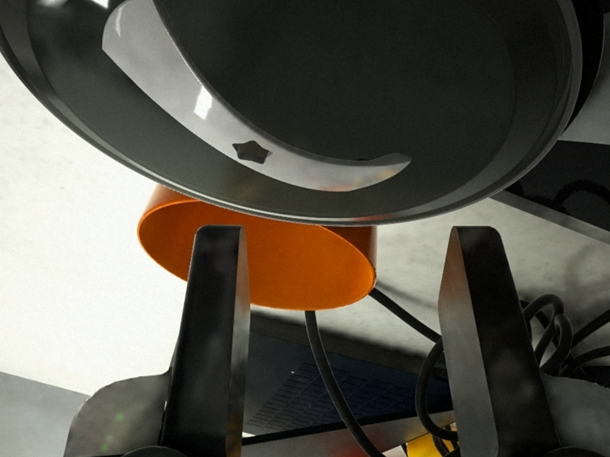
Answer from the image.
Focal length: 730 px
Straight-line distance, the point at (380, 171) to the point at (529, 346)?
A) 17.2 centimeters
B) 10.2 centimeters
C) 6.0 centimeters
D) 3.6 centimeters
C) 6.0 centimeters
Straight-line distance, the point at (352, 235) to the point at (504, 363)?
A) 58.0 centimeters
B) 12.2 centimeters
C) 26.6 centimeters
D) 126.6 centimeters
B) 12.2 centimeters
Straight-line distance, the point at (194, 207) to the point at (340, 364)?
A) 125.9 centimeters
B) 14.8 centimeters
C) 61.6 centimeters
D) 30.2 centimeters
D) 30.2 centimeters
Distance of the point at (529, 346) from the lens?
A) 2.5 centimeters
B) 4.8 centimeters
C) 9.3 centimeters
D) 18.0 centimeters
C) 9.3 centimeters
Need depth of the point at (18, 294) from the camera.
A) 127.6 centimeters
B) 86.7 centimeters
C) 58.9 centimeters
C) 58.9 centimeters
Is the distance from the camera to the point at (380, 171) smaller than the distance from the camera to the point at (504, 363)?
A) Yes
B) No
B) No
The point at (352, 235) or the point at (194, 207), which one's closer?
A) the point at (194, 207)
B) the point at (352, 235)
B) the point at (352, 235)
